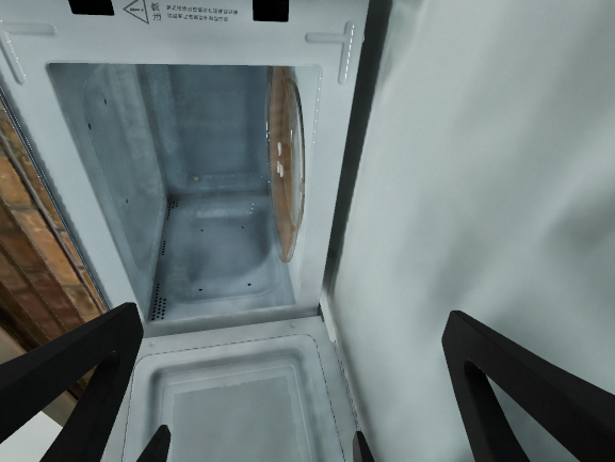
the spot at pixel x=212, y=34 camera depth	21.6 cm
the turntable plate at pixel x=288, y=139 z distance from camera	35.0 cm
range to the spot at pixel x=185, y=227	54.0 cm
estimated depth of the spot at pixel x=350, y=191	34.9 cm
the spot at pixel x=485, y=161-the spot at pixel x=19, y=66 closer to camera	The spot at pixel x=485, y=161
